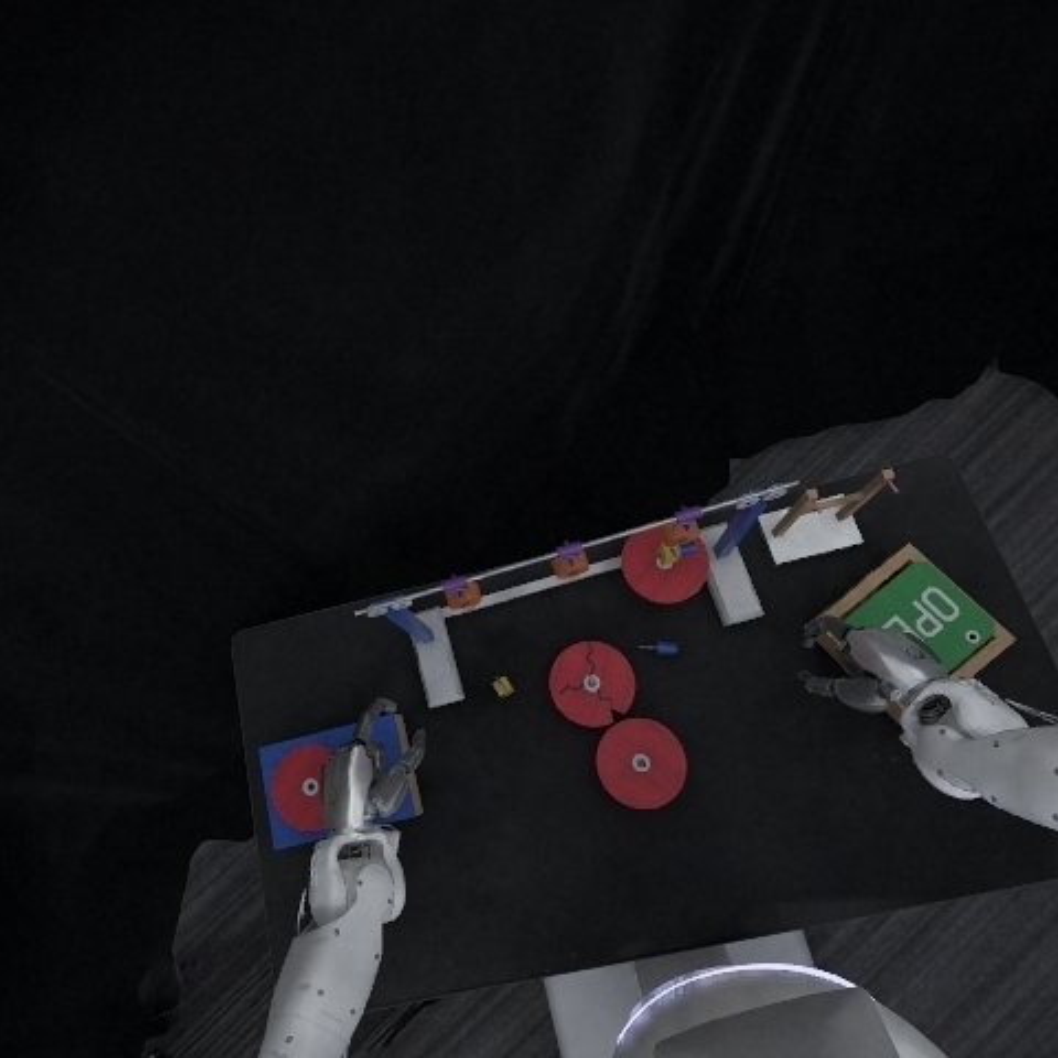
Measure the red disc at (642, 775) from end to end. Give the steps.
Actual span ≈ 12.3 cm
Opposite edges: (642, 718), (642, 808)
Apparent span = 808 - 718 = 90 px
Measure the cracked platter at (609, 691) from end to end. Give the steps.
Actual span ≈ 12.3 cm
Opposite edges: (591, 641), (591, 726)
Apparent span = 726 - 641 = 85 px
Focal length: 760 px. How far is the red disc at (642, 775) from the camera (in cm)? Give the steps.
Depth = focal length × actual span / apparent span = 760 × 12.3 / 90 = 103.9 cm
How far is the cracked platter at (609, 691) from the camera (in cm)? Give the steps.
Depth = focal length × actual span / apparent span = 760 × 12.3 / 85 = 110.0 cm
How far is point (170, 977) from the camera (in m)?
1.839
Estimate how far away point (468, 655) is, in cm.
122.0
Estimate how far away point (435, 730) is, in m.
1.197
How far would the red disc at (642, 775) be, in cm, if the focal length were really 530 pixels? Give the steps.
Depth = focal length × actual span / apparent span = 530 × 12.3 / 90 = 72.4 cm
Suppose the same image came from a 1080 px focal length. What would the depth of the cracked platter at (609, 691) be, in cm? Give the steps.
Depth = focal length × actual span / apparent span = 1080 × 12.3 / 85 = 156.3 cm
